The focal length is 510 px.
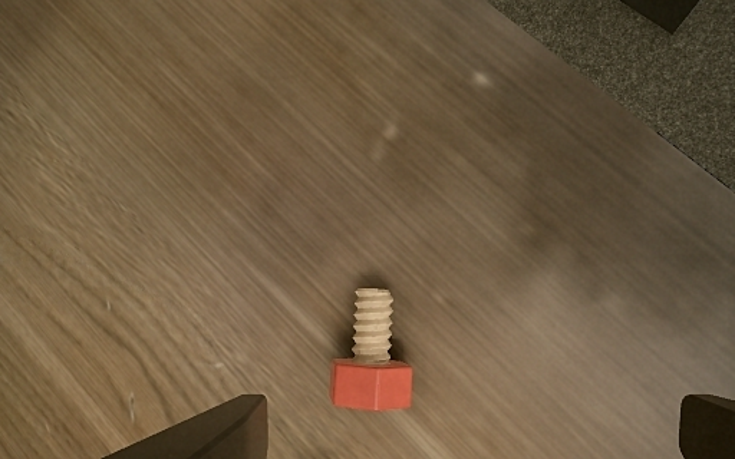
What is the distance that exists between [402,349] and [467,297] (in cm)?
2.8

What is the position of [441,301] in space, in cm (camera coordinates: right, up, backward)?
(2.4, -2.3, -16.4)

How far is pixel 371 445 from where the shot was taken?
0.582 ft

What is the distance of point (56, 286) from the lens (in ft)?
0.73

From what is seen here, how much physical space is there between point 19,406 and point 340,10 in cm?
23.0

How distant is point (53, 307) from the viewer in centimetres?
22.5

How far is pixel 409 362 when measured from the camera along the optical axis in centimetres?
16.9

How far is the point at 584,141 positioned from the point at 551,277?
40 mm

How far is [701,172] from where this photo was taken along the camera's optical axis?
0.14 metres

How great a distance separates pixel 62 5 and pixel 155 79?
56mm

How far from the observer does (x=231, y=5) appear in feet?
0.59

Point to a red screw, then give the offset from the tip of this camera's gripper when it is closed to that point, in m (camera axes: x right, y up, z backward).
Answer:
[384, 390], offset (-0.013, -0.013, -0.060)

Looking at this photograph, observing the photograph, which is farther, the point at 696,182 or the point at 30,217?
the point at 30,217

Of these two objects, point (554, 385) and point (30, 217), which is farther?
point (30, 217)

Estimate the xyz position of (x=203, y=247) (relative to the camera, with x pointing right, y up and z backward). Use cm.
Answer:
(-6.3, -0.7, -19.4)

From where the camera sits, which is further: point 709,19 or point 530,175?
point 709,19

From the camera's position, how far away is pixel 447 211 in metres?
0.16

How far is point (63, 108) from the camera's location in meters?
0.21
